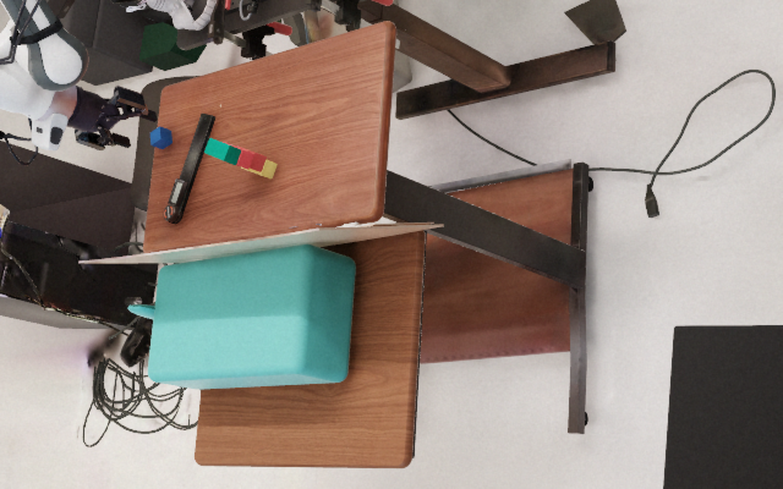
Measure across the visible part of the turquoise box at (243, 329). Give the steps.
Real span ~ 24.1 cm
Opposite edges: (240, 254), (247, 387)
Span in pixels = sqrt((247 - 240)**2 + (387 - 254)**2) = 133 px
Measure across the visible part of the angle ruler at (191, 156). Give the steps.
Real span ~ 21.6 cm
Opposite edges: (170, 222), (206, 113)
Span in pixels = sqrt((206 - 170)**2 + (222 - 113)**2) = 115 px
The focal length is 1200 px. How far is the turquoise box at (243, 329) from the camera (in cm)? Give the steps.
Distance from the camera = focal length * real span / span in pixels = 1200 * 24.1 / 133 = 217.4 cm
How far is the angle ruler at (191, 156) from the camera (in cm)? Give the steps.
Distance from the camera = focal length * real span / span in pixels = 1200 * 21.6 / 115 = 225.4 cm
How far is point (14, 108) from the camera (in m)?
2.052
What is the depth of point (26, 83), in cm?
203.9
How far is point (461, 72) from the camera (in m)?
2.662
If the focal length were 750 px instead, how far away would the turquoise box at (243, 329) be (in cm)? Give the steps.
Distance from the camera = focal length * real span / span in pixels = 750 * 24.1 / 133 = 135.9 cm
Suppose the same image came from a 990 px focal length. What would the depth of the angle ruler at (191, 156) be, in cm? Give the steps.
Distance from the camera = focal length * real span / span in pixels = 990 * 21.6 / 115 = 185.9 cm
